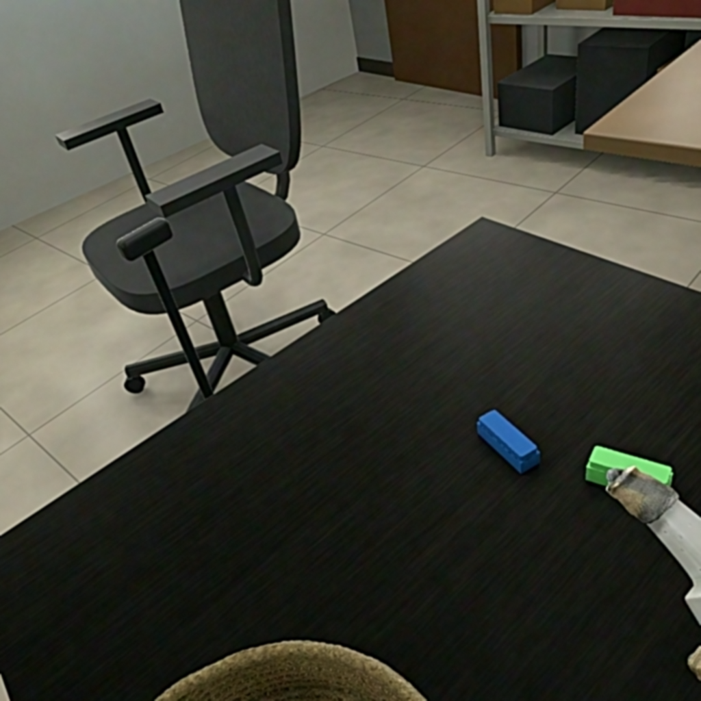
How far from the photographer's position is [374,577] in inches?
18.75

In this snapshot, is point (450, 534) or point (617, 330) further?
point (617, 330)

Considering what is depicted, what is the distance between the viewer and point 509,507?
1.645 feet

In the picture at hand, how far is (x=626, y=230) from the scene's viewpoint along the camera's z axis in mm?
2116

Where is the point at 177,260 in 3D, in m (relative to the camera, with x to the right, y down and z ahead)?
(-0.384, -0.200, 1.475)

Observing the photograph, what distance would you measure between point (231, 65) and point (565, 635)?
1410 millimetres

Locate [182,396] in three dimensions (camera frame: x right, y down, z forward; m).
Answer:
(-0.474, 0.128, 1.870)

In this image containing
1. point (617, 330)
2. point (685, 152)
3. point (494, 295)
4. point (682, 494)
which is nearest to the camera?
point (682, 494)

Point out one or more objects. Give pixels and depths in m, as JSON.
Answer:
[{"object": "blue toy brick", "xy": [502, 438], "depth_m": 0.532}]

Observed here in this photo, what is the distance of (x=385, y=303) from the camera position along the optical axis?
0.73 meters

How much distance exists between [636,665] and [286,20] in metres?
1.25

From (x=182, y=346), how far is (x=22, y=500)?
1.02 metres

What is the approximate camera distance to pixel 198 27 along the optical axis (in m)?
1.55

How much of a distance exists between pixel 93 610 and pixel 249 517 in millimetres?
132

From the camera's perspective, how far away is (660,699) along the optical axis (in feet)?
1.25

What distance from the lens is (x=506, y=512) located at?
19.63 inches

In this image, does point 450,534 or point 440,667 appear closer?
point 440,667

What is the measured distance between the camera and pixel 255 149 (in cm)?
131.8
